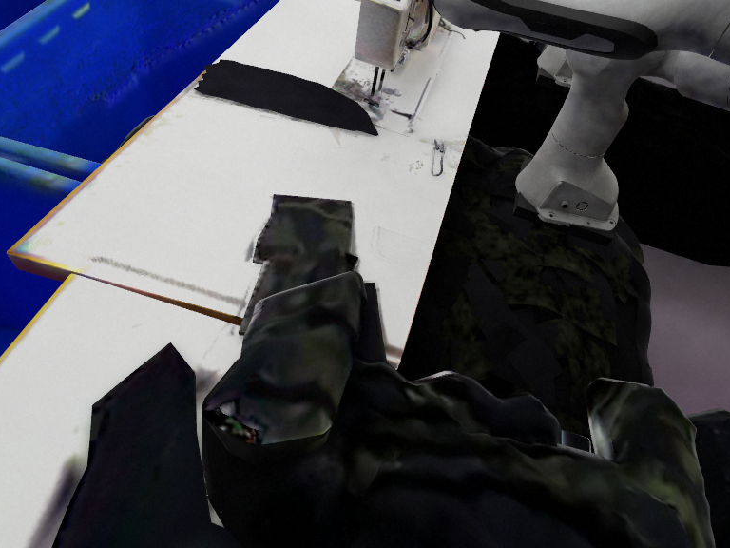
Is the spot at column 148, row 114 farther from the camera than the spot at column 262, row 326? Write 1 for yes and 0 for no.
1

The spot at column 124, row 108 is how far from the camera? [cm] Reply in plain English.
182.3 cm, roughly.

Length of the straight line joining the spot at column 144, row 481 and the spot at column 148, row 114? [cm] Reply in plain English.
Roughly 174.6 cm in a straight line.

